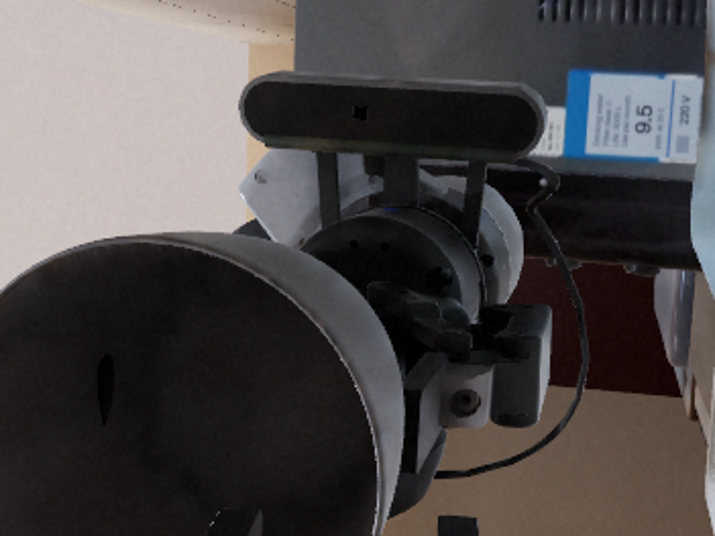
The spot at pixel (221, 378) is at a depth of 24.2 cm.
The spot at pixel (620, 51) is at a depth of 70.1 cm.
The spot at pixel (345, 286) is at a depth of 20.8 cm.
The spot at pixel (339, 190) is at a depth of 40.2 cm.
The spot at pixel (553, 106) is at a depth of 72.2 cm.
The spot at pixel (453, 88) is at a depth of 34.0 cm.
Measured from the camera, the spot at pixel (711, 115) is 42.7 cm away.
